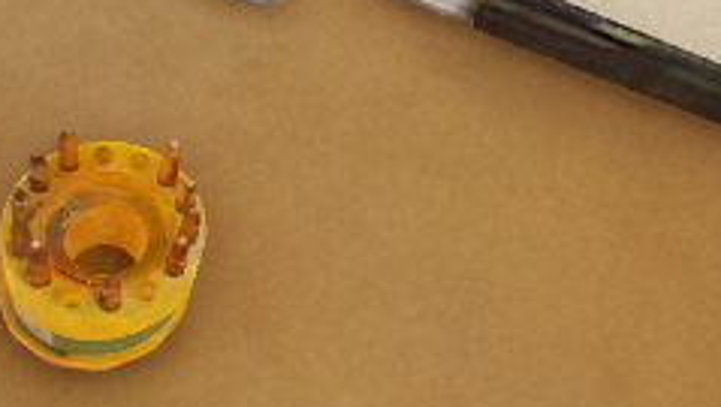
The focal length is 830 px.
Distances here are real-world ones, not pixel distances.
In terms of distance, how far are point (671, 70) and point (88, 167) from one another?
189mm

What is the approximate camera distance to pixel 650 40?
0.865ft

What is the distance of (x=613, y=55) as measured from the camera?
27.2cm

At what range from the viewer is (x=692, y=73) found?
271 mm

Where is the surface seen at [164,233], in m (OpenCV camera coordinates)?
(-0.044, 0.006, 0.189)

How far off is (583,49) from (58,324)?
7.24 inches

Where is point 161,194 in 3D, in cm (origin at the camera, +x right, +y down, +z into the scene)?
(-4.4, -0.2, 18.5)

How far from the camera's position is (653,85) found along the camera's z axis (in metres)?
0.281

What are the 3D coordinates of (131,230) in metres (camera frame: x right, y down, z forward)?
(-0.053, 0.006, 0.198)

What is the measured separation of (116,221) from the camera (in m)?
0.197

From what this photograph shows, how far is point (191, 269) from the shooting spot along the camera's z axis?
180mm

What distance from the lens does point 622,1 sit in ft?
0.990

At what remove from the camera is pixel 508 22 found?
0.887 feet

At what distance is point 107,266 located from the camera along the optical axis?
207 mm
